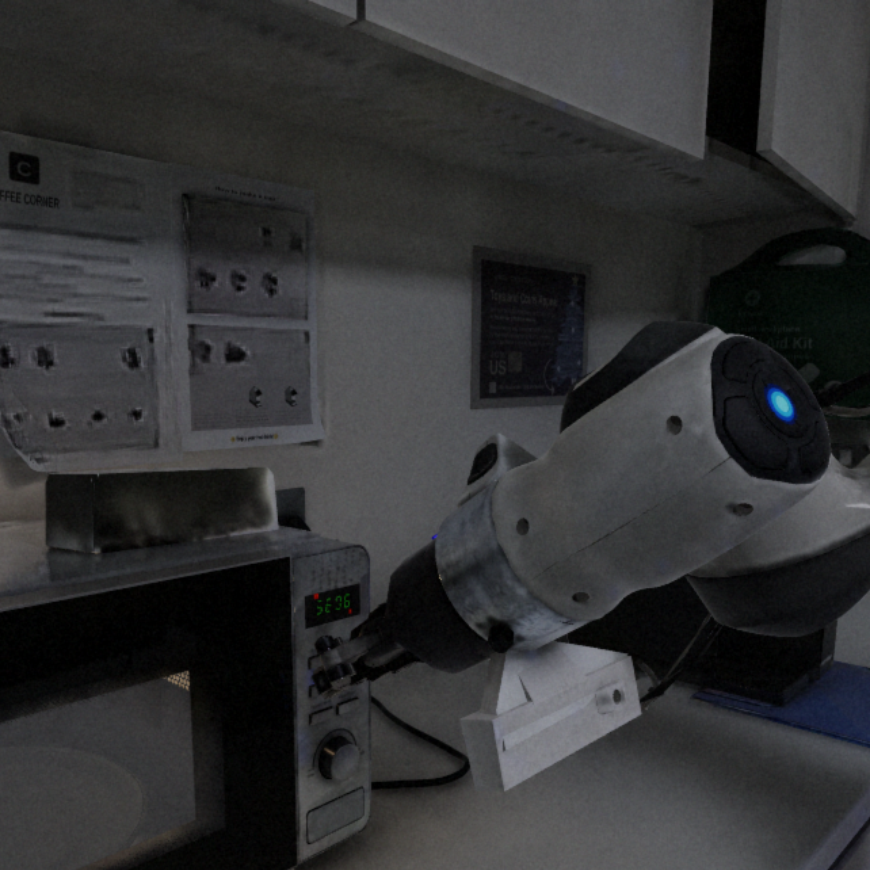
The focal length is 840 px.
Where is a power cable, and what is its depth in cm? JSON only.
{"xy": [449, 748], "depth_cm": 85.0}
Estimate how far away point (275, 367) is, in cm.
95.9
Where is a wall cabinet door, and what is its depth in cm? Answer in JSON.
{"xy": [828, 113], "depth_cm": 120.5}
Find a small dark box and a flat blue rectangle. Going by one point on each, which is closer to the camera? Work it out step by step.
Small dark box: at (164, 510), depth ≈ 63.2 cm
Flat blue rectangle: at (842, 697), depth ≈ 97.7 cm
Depths: 63.2 < 97.7
Answer: small dark box
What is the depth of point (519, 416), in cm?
130.7
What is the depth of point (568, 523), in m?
0.377
